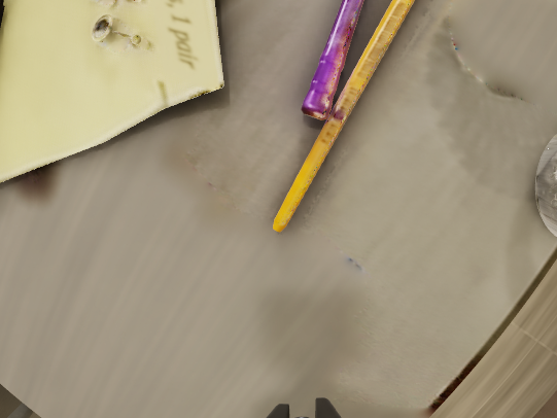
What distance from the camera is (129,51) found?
159 mm

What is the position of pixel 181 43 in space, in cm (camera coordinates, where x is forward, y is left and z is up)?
(15.3, 3.9, 6.5)

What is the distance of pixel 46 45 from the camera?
0.166 m

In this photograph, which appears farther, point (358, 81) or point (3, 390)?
point (3, 390)

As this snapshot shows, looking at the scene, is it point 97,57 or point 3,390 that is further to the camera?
point 3,390

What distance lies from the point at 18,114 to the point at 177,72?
9.0 centimetres

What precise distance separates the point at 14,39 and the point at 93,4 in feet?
0.164

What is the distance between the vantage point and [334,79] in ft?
0.500

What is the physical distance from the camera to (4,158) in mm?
175

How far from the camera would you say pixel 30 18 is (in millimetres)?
164

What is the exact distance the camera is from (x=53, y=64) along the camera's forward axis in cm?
16.7

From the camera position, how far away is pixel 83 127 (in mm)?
170

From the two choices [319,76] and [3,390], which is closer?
[319,76]

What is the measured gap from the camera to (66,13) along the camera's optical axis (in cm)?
16.2

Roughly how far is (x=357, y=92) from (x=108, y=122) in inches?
4.18

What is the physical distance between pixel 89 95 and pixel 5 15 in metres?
0.075

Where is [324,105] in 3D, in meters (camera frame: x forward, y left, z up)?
(0.153, -0.017, 0.039)

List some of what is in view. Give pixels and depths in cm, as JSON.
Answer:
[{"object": "yellow paper", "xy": [86, 84], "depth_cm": 16.6}]
